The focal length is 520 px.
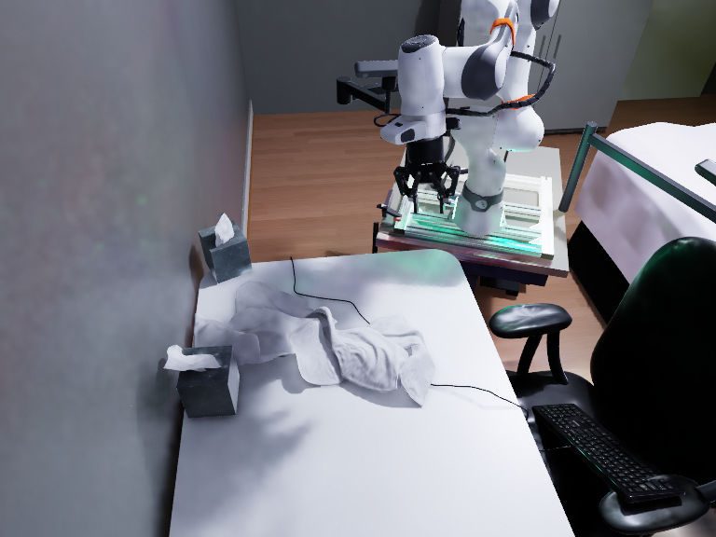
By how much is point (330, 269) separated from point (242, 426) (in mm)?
564

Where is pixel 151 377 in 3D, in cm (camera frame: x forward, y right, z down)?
(105.9, -41.9, 22.1)

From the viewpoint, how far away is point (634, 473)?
120.4 centimetres

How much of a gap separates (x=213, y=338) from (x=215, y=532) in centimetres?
44.7

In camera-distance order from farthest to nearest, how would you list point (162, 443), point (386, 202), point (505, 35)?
point (386, 202), point (162, 443), point (505, 35)

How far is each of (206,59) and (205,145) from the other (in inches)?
16.48

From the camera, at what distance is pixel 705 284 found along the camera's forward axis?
124.2 cm

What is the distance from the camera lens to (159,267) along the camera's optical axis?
118.0 centimetres

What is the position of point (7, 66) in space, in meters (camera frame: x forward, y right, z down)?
(0.610, -0.410, -0.236)

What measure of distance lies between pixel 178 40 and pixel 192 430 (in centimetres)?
112.6

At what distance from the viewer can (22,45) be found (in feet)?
2.127

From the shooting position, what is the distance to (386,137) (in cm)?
102.9

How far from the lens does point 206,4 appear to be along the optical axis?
216.0 cm

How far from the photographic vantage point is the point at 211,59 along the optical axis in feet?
7.131

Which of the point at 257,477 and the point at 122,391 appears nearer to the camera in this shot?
the point at 122,391

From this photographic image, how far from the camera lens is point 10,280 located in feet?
1.913

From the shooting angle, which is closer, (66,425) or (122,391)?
(66,425)
